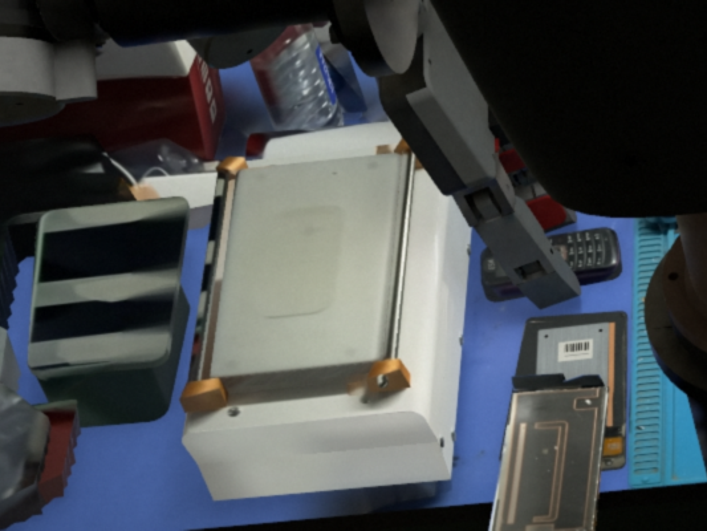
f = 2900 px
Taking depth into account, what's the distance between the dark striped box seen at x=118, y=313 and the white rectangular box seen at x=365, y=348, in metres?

0.26m.

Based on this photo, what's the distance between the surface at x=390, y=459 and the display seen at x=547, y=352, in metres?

0.17m.

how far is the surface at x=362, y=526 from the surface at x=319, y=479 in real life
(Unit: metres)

0.05m.

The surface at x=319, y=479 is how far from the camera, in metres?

2.18m.

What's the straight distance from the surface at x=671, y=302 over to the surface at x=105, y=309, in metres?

0.74m.

